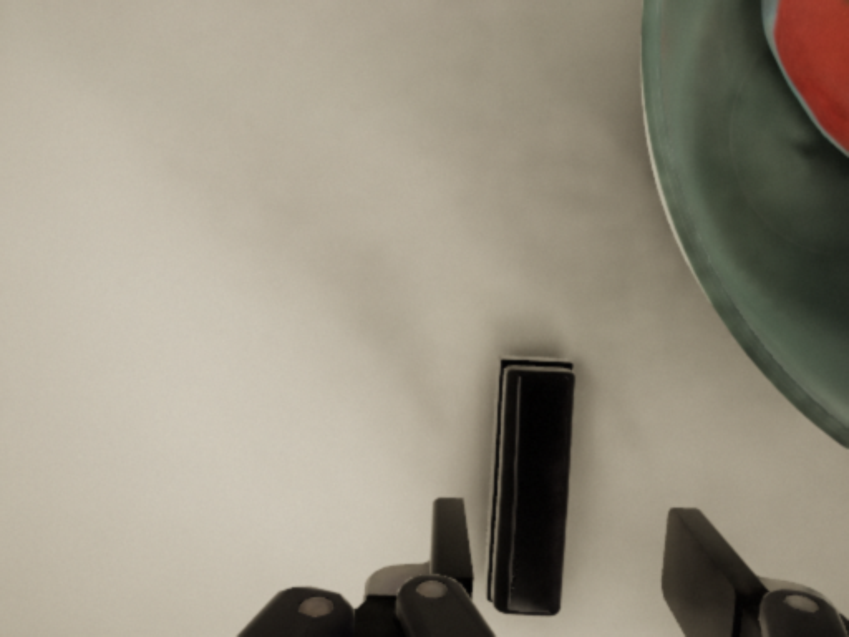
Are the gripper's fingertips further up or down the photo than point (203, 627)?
up

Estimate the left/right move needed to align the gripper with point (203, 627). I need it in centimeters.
left 9.6 centimeters

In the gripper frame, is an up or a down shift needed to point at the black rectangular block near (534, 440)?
up

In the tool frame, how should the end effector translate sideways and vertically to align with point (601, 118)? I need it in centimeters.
right 1.8 centimeters / up 9.7 centimeters

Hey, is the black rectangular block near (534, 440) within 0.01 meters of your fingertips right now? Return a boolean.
false

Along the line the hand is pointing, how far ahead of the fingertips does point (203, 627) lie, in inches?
1.5 inches

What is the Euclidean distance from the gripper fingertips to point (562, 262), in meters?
0.078 meters

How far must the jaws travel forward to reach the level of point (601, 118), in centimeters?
5.7 centimeters

